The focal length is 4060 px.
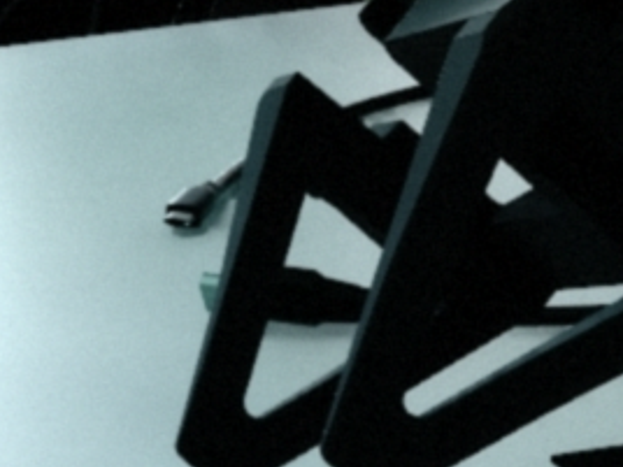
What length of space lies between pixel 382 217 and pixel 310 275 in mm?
288

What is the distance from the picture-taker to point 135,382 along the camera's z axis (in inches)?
41.08

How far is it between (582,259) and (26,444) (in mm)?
257

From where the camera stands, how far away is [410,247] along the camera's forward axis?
2.236 feet

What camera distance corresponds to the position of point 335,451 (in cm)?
68.3

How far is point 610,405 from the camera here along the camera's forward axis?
99.3 cm

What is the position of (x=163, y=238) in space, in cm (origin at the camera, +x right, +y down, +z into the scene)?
(-4.4, 0.1, 120.2)

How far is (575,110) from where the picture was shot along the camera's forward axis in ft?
2.233

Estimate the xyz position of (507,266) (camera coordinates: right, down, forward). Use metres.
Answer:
(0.038, 0.006, 0.796)

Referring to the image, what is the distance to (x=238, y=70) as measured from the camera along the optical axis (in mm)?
1454

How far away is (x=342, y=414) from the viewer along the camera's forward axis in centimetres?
68.3

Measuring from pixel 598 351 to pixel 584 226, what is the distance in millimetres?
23

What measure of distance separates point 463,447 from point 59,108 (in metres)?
0.733

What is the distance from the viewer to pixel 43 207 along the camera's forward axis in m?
1.253

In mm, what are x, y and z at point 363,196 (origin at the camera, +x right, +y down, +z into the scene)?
(10, -7, 787)

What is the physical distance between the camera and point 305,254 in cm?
117.0
